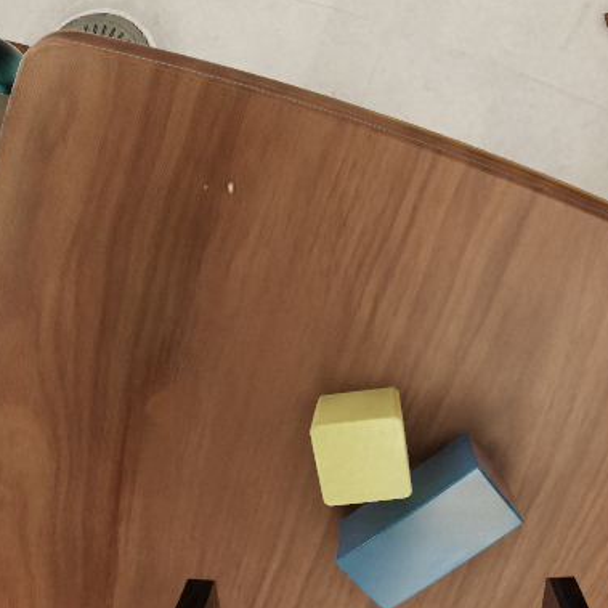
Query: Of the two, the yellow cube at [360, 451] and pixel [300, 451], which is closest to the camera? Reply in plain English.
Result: The yellow cube at [360, 451], by the look of it.
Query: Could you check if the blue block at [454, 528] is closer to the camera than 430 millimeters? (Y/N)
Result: Y.
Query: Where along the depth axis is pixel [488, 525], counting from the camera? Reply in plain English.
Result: Close to 194 millimeters.
